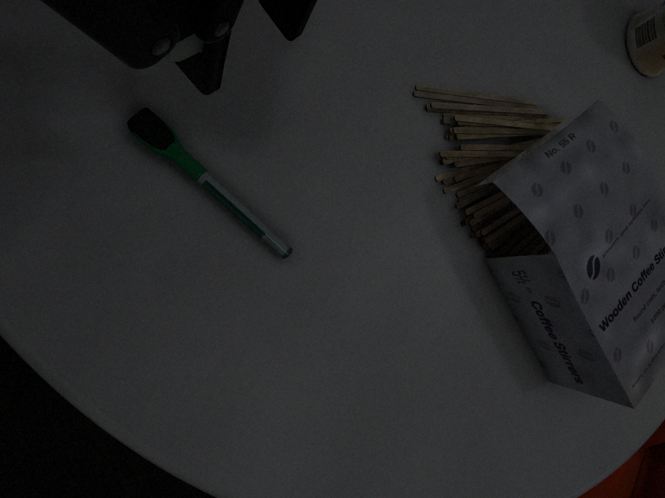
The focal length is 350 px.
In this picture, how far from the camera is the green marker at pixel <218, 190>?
About 223 millimeters.
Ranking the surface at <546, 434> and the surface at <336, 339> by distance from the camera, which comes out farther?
The surface at <546, 434>.
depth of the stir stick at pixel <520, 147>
About 317 millimeters.
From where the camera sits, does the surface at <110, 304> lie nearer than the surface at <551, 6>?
Yep.
